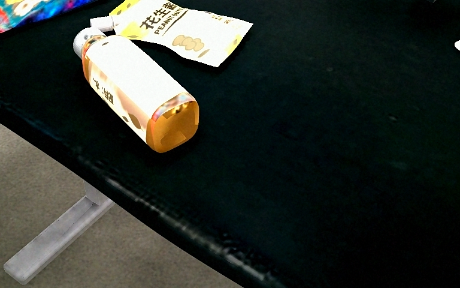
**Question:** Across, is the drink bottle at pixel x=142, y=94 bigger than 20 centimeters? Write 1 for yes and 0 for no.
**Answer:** 0

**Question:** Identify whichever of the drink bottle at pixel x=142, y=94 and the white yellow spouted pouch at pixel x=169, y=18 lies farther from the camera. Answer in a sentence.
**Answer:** The white yellow spouted pouch is further.

